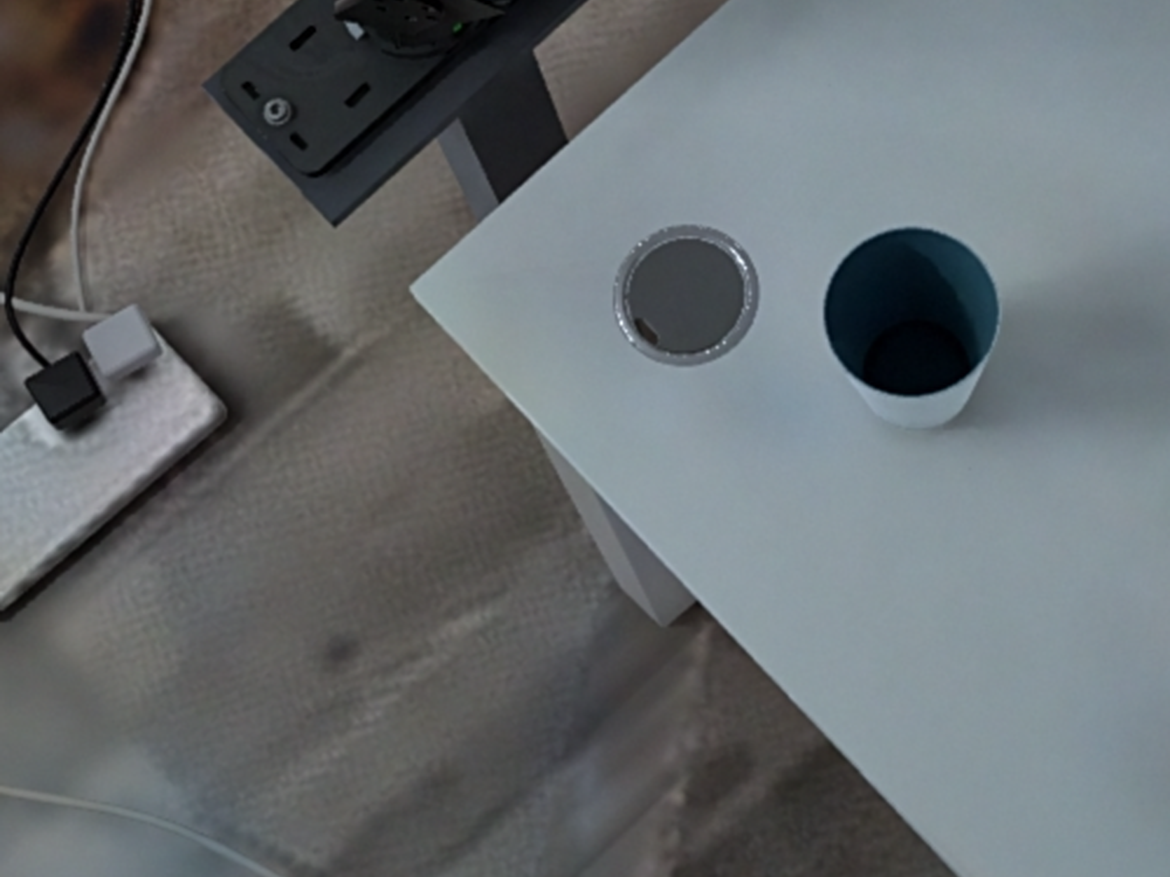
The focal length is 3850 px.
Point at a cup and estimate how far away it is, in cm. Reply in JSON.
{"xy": [925, 323], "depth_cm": 180.1}
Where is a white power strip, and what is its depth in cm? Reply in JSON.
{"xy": [76, 457], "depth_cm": 255.7}
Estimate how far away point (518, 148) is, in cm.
202.2
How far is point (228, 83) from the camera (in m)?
1.830
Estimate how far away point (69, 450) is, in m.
2.558
